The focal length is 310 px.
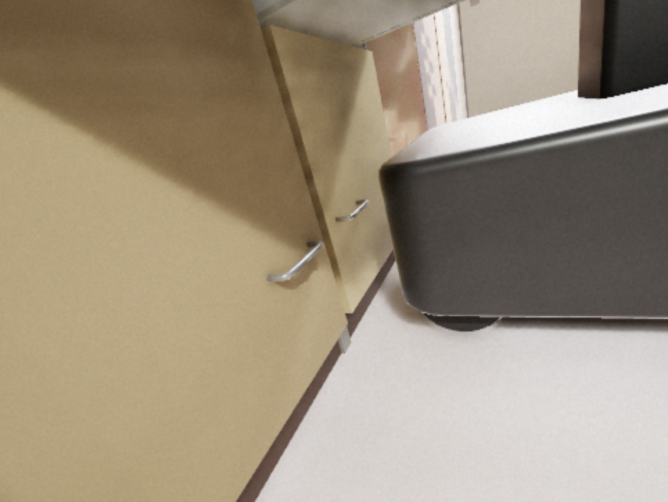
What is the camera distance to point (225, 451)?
0.968 ft

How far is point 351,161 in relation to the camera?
0.599 m

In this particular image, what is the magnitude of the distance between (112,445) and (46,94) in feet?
0.779

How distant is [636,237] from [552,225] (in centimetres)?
7.7

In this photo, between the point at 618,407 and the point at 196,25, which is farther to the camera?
the point at 618,407

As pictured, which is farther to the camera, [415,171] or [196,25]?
[415,171]

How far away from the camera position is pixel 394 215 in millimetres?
434

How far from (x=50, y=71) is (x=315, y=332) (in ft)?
1.213

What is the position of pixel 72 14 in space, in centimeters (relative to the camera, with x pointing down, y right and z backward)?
(-15.8, -17.6, -21.8)

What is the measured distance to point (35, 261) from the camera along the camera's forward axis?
0.189 meters

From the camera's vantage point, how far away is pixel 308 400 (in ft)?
1.528

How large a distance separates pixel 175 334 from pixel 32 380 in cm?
9.0

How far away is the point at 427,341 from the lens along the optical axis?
1.751ft

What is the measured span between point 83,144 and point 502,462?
482mm

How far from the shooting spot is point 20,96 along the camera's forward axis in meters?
0.190

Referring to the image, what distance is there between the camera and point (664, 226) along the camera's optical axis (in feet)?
1.011

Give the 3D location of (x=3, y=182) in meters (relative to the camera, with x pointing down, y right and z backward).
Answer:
(-0.037, -0.188, -0.180)

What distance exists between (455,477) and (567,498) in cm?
10.1

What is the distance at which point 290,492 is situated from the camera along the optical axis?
35.8cm

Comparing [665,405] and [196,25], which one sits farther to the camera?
[665,405]

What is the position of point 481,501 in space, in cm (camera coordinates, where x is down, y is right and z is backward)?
(25.5, 15.0, -30.0)
